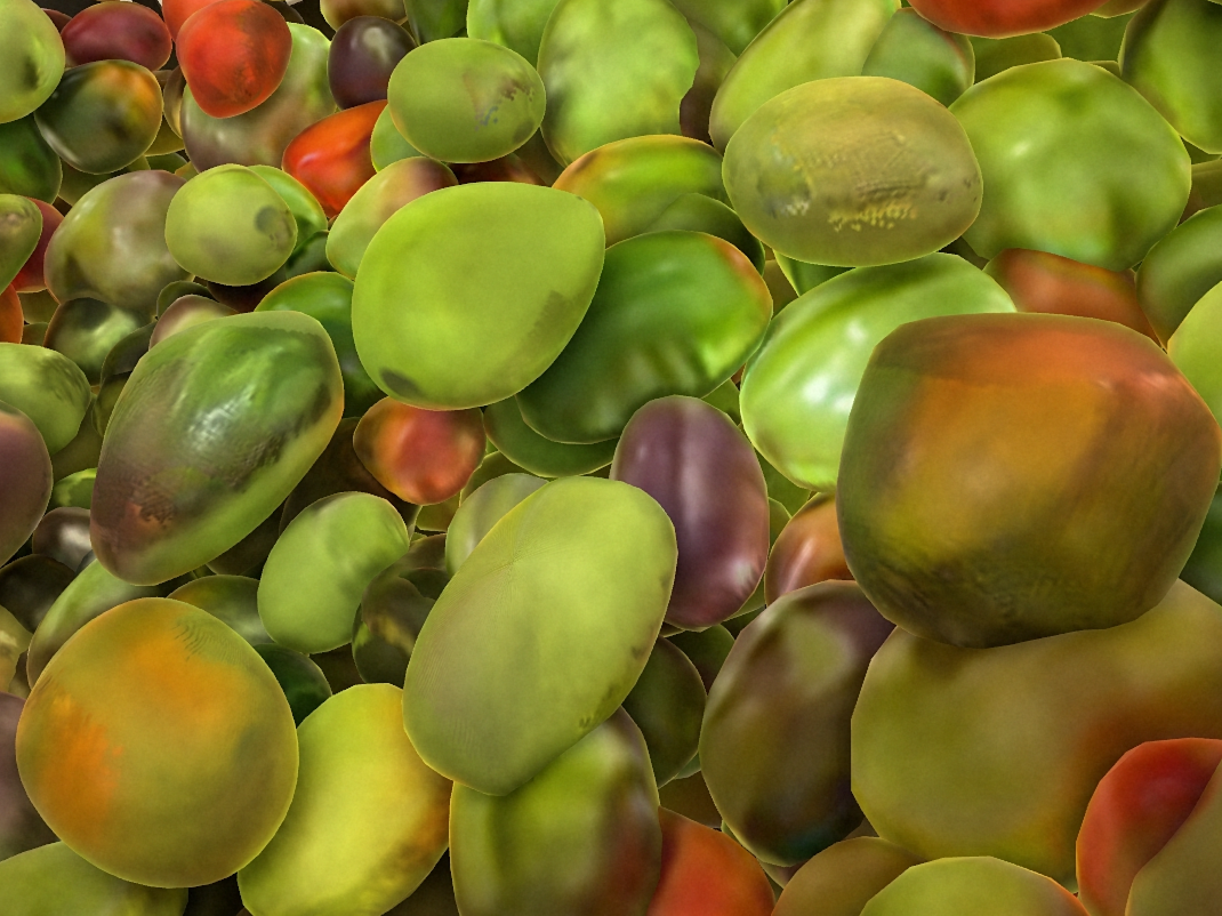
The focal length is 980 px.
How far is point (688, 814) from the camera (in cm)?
22.5
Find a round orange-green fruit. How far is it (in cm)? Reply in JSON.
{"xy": [211, 758], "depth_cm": 14.5}
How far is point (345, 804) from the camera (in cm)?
16.1
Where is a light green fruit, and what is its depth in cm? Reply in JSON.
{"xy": [473, 251], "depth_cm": 18.0}
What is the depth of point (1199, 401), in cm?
12.5
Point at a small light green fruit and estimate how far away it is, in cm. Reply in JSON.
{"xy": [244, 221], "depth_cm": 24.8}
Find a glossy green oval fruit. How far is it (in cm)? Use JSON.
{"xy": [198, 449], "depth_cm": 19.6}
